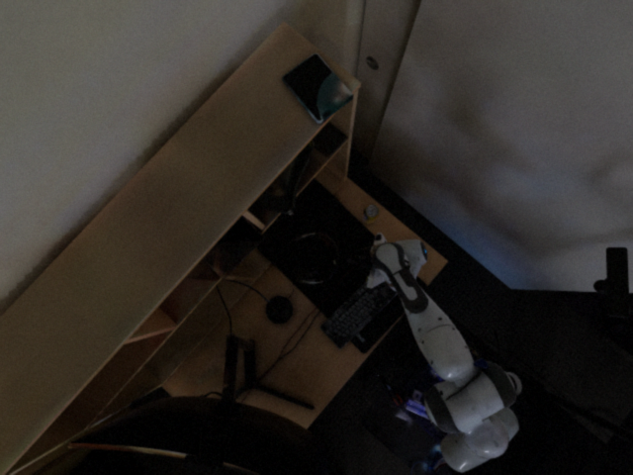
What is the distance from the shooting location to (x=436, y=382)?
146.0 cm

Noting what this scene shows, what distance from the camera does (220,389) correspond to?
4.857 feet

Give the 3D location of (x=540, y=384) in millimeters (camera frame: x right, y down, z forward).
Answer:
(937, 614, 1448)

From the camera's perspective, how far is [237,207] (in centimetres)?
79.2

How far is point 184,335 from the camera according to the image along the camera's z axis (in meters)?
1.498

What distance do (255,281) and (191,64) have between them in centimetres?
96.3

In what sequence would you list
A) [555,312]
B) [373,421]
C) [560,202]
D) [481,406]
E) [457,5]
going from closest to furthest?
[481,406] → [457,5] → [560,202] → [373,421] → [555,312]

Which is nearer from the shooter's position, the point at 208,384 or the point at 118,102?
the point at 118,102

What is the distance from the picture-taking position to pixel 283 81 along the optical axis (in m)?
0.822

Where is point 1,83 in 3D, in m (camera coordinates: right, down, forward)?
(-0.452, -0.221, 0.497)

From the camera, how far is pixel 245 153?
809 millimetres

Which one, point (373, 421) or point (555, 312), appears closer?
point (373, 421)

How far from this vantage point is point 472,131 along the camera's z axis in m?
1.236

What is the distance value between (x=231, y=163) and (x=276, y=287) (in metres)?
0.818

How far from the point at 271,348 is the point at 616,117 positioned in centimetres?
136.1

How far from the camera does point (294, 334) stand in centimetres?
149.7

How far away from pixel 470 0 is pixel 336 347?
1262mm
